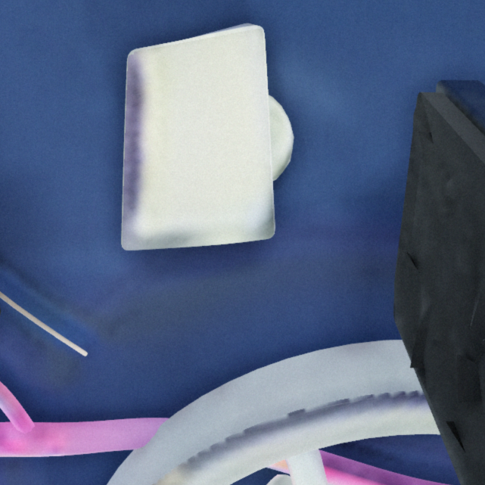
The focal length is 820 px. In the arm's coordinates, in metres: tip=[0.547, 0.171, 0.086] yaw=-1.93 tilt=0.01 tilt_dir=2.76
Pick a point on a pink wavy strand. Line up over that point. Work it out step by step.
Pink wavy strand: pixel (104, 436)
Going straight down, the gripper lands at: (198, 175)
Error right in the picture ≈ -0.013 m
Error up in the picture ≈ -0.042 m
Picture right, in the arm's axes = (cos(yaw), sin(yaw)) = (cos(-1.93), sin(-1.93)) = (-0.352, -0.936)
Picture up, in the arm's axes = (-sin(yaw), cos(yaw)) = (0.936, -0.352)
Move = error right × picture right + error up × picture up = -0.013 × (-0.352, -0.936) + (-0.042) × (0.936, -0.352) = (-0.035, 0.027) m
New position = tip + move = (0.547, 0.171) + (-0.035, 0.027) = (0.512, 0.198) m
Distance to move = √((-0.035)² + 0.027²) = 0.044 m
Lined up already (within 0.02 m)? 0.044 ≥ 0.02, so no
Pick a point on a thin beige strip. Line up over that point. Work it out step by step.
Thin beige strip: pixel (20, 311)
Going straight down, the gripper lands at: (198, 175)
Error right in the picture ≈ -0.023 m
Error up in the picture ≈ -0.024 m
Picture right, in the arm's axes = (cos(yaw), sin(yaw)) = (cos(-1.93), sin(-1.93)) = (-0.352, -0.936)
Picture up, in the arm's axes = (-sin(yaw), cos(yaw)) = (0.936, -0.352)
Move = error right × picture right + error up × picture up = -0.023 × (-0.352, -0.936) + (-0.024) × (0.936, -0.352) = (-0.014, 0.030) m
New position = tip + move = (0.547, 0.171) + (-0.014, 0.030) = (0.533, 0.201) m
Distance to move = √((-0.014)² + 0.030²) = 0.033 m
Lined up already (within 0.02 m)? 0.033 ≥ 0.02, so no
